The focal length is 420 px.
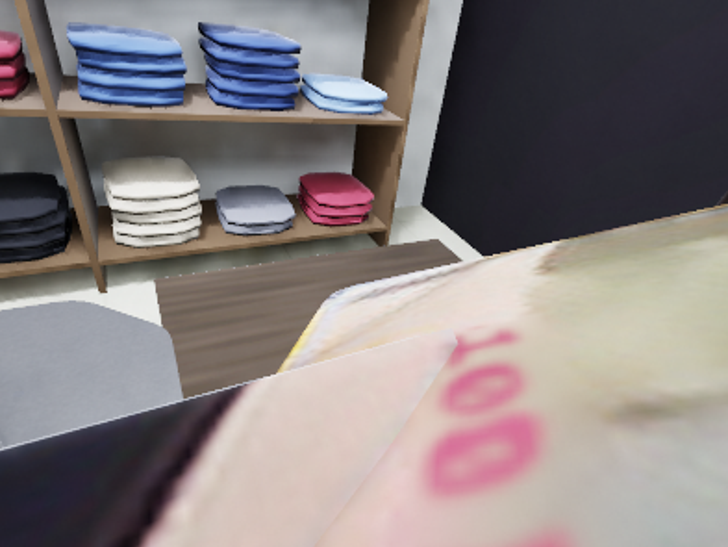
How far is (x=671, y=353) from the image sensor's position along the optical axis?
0.05m

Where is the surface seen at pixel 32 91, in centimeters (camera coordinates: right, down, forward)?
(-83.9, -46.8, 117.9)

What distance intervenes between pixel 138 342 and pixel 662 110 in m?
1.38

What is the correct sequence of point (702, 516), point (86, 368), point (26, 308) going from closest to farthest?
1. point (702, 516)
2. point (86, 368)
3. point (26, 308)

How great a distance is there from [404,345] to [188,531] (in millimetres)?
36

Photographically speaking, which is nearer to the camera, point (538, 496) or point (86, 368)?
point (538, 496)

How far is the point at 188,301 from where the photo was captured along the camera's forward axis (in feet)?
3.69

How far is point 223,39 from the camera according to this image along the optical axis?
1186 millimetres

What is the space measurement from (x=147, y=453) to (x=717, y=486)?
0.06m

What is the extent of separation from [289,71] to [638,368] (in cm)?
144.0

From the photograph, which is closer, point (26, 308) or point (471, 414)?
point (471, 414)

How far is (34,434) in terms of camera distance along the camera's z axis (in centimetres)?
56.9

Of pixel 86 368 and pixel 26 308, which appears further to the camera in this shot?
pixel 26 308

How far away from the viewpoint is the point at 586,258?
0.262ft

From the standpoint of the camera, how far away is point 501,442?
0.148 ft

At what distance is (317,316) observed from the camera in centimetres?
9.3

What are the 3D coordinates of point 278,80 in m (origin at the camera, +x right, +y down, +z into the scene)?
(-0.239, -0.572, 1.278)

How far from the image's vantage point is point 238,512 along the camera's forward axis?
0.04m

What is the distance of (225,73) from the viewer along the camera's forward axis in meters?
1.24

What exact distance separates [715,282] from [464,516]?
54mm

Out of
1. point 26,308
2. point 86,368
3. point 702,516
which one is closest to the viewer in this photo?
point 702,516

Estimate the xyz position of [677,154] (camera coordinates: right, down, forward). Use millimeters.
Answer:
(873, -329, 1070)

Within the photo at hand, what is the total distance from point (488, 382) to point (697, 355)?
0.03 meters
